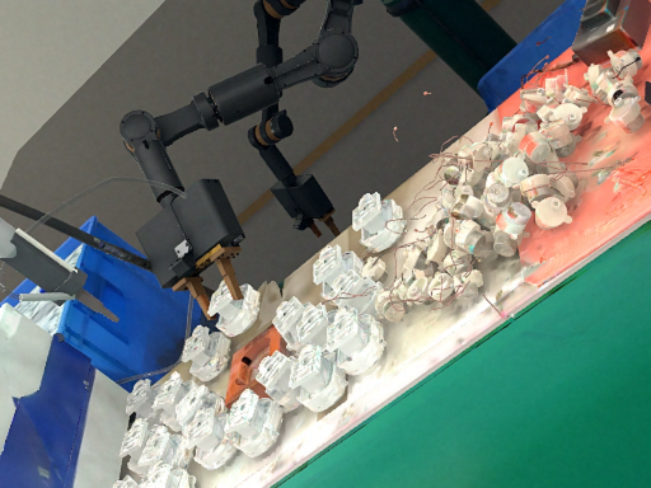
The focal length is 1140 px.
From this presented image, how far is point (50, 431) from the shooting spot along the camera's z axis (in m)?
1.57

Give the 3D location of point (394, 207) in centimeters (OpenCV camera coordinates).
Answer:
(9.0, -4.7, 148.2)

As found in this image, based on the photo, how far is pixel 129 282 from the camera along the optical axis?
212.6 cm

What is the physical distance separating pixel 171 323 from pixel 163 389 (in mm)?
533

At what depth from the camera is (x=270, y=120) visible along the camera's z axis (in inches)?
98.41

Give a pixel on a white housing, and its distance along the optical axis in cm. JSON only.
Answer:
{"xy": [246, 308], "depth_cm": 149.8}

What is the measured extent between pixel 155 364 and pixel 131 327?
0.08m

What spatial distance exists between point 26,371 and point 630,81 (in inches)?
35.96

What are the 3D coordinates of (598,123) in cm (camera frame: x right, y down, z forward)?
(30.7, -13.5, 128.4)

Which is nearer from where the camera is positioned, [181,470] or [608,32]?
[608,32]

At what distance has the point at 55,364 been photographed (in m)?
1.67

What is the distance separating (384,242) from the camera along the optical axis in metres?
1.47

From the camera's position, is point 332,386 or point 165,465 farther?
point 165,465

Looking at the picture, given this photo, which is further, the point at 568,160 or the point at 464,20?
the point at 464,20

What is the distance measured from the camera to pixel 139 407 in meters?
1.66

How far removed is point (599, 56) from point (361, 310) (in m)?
0.41

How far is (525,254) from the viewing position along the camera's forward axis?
4.040 feet

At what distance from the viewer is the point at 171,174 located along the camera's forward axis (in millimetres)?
1553
